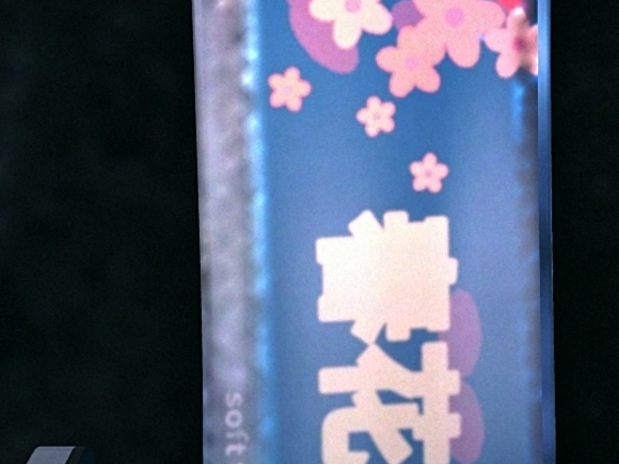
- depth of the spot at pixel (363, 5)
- 5.3 inches or so.
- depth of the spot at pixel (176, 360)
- 6.7 inches or so.
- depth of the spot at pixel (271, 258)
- 5.2 inches or so.
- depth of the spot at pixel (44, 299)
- 6.7 inches or so.
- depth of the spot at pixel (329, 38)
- 5.3 inches or so.
